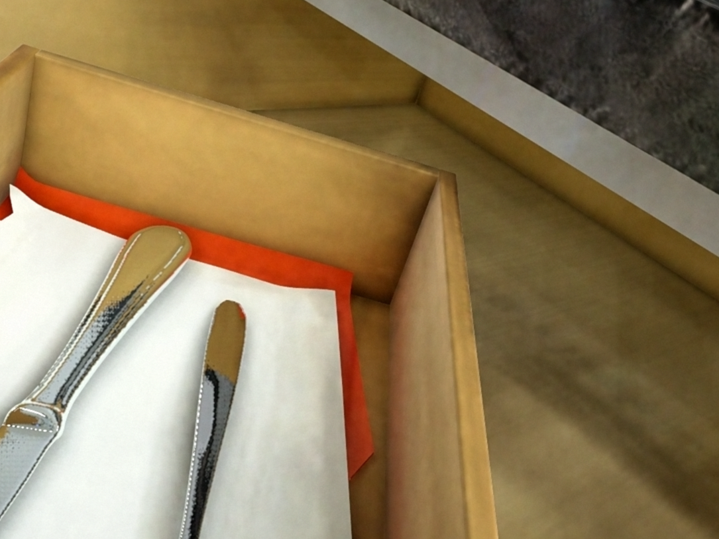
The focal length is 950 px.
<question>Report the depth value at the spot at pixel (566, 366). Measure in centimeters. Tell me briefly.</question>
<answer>The distance from the camera to the spot at pixel (566, 366) is 36.8 centimeters.</answer>
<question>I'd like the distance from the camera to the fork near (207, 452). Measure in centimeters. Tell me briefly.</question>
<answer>In this image, the depth of the fork near (207, 452) is roughly 23.8 centimeters.</answer>
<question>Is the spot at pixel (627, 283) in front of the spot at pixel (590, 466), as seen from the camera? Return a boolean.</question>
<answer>false</answer>
